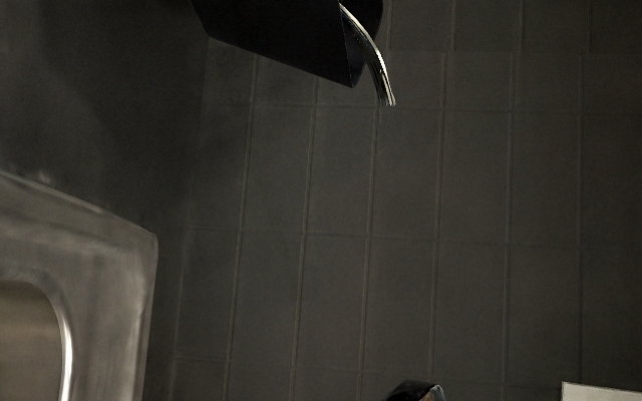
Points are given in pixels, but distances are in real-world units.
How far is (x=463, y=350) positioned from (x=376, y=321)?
0.06 m

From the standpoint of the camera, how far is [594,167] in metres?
0.49

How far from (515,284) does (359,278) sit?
10.9cm

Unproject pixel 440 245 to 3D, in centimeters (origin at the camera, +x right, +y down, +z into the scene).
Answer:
(8.6, 3.2, 49.8)

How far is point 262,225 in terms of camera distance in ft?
1.70

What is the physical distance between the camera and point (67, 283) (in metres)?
0.35

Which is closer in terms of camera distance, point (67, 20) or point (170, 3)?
point (67, 20)

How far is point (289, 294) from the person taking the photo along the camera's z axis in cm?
50.7

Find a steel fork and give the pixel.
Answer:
[369, 57]

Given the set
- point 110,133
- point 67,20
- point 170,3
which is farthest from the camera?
point 170,3

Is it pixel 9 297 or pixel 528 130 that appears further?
pixel 528 130

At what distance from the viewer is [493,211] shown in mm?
497

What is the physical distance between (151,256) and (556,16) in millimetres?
338

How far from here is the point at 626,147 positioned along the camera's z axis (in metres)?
0.49

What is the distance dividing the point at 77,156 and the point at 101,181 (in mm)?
30

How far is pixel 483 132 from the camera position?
50.7cm

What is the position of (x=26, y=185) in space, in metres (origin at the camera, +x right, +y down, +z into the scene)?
(-0.128, -0.006, 0.302)

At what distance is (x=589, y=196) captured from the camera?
48.9 centimetres
